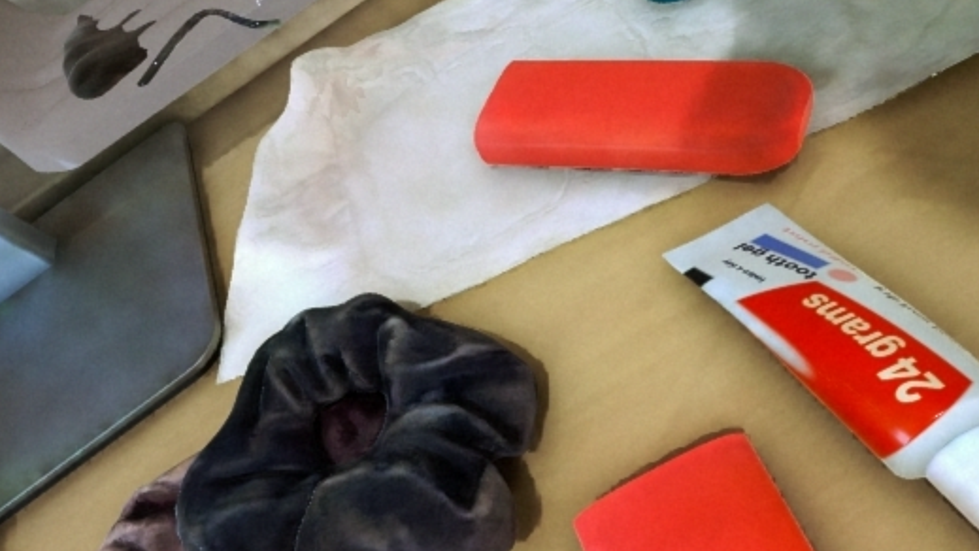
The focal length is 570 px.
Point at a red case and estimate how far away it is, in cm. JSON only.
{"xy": [723, 127], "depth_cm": 16.0}
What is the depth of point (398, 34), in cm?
27.7
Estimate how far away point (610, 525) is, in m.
0.114
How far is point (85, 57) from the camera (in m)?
0.319
